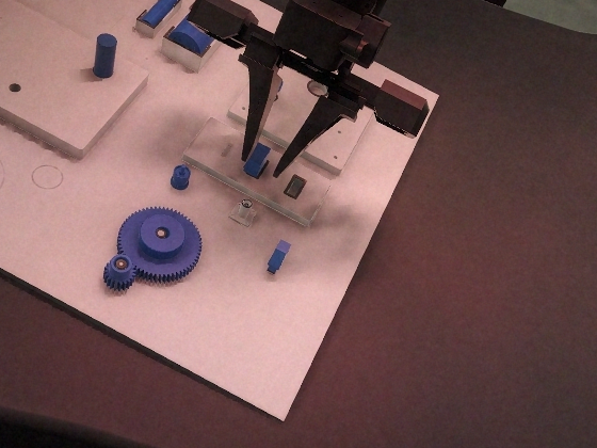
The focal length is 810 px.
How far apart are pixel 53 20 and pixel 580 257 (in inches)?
20.31

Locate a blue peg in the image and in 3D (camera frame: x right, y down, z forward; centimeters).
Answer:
(109, 42), at (-15.1, -14.5, 64.7)

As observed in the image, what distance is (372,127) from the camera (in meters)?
0.745

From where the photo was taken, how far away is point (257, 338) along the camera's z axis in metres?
0.590

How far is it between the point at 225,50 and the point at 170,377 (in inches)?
12.88

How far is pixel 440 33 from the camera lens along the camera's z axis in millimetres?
863

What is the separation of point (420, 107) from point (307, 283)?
16.1cm

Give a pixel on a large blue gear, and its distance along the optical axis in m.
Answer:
(159, 264), 0.592 m

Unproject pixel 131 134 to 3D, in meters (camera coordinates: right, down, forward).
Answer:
(-0.137, -0.073, 0.664)

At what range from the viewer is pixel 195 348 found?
0.573m

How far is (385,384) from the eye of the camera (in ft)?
1.989

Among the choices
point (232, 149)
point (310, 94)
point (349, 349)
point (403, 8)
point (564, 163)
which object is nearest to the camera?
point (349, 349)

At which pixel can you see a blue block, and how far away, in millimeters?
[277, 261], 613 millimeters

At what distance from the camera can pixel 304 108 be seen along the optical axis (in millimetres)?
723

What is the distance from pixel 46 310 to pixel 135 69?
0.230 m

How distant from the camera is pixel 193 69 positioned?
0.722 m

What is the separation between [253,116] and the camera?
602mm

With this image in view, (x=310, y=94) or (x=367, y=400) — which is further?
(x=310, y=94)

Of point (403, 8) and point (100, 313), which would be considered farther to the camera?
point (403, 8)

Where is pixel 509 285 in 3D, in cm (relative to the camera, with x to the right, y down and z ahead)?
(18.1, 5.3, 69.3)
